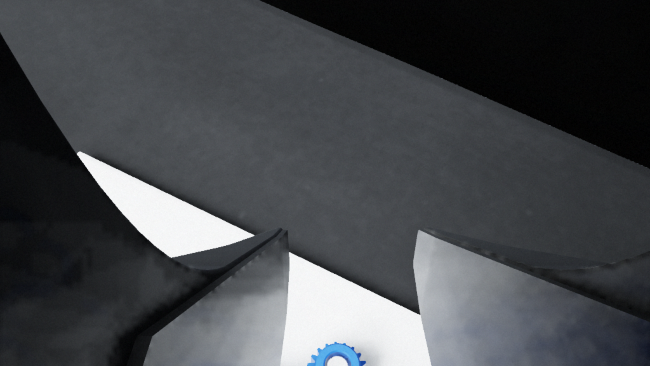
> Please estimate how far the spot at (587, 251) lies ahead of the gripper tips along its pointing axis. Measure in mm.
85 millimetres
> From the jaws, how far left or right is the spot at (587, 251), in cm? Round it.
11 centimetres to the right
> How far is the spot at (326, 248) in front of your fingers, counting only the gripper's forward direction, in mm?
86 millimetres
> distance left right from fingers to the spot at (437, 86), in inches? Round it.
2 inches to the right
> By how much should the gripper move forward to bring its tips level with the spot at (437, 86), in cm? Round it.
18 centimetres
